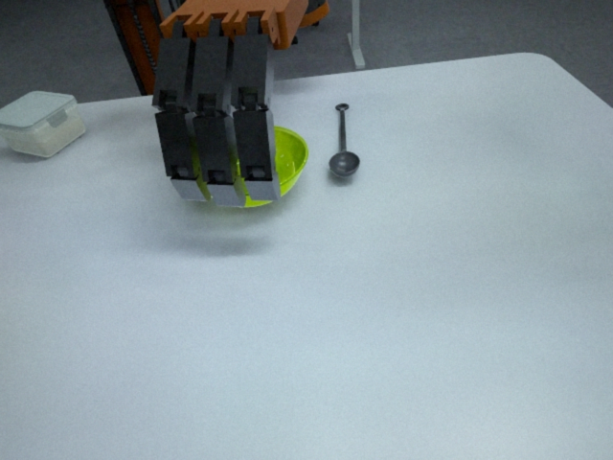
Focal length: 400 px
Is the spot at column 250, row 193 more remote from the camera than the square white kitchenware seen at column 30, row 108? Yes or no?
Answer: no
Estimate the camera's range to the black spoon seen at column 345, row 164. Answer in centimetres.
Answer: approximately 54.3 cm
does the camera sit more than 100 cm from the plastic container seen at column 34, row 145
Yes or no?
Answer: no
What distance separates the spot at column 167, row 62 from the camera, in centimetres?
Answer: approximately 37.2 cm
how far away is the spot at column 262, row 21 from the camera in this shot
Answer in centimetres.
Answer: approximately 35.4 cm
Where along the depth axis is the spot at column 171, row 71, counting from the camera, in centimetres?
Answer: approximately 37.0 cm
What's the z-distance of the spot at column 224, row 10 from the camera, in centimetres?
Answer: approximately 38.1 cm
